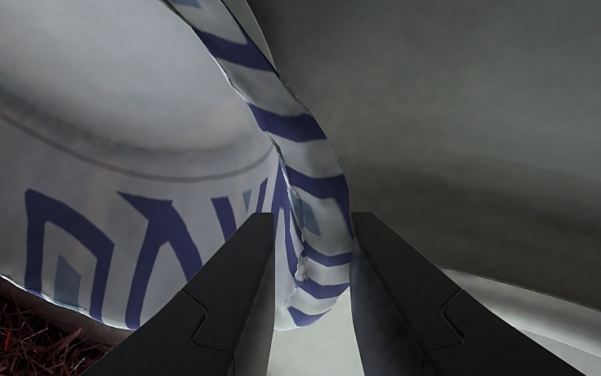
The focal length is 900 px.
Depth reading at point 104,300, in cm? 21.9
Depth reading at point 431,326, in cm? 11.6
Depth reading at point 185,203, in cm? 21.5
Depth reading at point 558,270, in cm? 20.4
